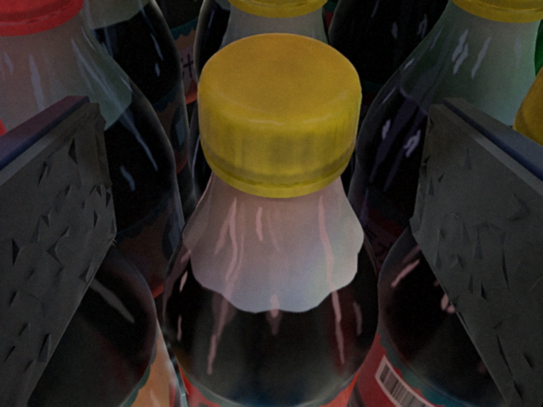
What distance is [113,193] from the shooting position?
0.498 feet

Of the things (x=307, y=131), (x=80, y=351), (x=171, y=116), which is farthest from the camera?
(x=171, y=116)

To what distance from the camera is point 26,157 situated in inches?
2.40

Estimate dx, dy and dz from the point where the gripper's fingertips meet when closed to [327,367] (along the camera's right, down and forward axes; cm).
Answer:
(1.4, 4.4, 2.8)

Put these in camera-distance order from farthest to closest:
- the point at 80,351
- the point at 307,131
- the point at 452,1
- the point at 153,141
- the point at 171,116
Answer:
the point at 171,116 → the point at 153,141 → the point at 452,1 → the point at 80,351 → the point at 307,131

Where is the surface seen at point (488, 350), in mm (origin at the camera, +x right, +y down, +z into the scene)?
(27, 18, 64)

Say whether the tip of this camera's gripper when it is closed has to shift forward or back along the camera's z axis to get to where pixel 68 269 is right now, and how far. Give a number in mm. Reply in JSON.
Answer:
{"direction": "back", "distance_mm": 21}

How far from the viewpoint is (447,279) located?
7.8 centimetres

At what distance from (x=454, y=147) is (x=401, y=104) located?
0.287 feet

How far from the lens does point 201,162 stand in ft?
0.541

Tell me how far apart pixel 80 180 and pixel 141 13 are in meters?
0.134

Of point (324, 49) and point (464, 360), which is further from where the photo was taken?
point (464, 360)

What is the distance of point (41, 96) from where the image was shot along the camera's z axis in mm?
133

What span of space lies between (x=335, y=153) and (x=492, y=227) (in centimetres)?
3.2

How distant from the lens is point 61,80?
133 mm

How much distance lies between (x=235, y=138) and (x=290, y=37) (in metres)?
0.025

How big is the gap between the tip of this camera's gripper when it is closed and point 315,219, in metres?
0.015

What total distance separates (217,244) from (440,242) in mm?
46

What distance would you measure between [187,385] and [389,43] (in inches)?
5.92

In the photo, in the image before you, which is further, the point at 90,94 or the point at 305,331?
the point at 90,94

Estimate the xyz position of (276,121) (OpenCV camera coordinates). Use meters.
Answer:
(0.001, -0.013, 0.079)

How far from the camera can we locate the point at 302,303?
107 mm

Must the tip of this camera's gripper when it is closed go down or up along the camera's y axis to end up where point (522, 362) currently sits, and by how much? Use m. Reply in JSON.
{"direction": "down", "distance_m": 0.023}

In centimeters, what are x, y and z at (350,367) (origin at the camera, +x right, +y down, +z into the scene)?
(2.0, 4.1, 12.7)

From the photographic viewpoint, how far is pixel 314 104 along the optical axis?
81mm

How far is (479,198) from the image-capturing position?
0.066m

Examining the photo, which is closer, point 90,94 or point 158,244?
point 90,94
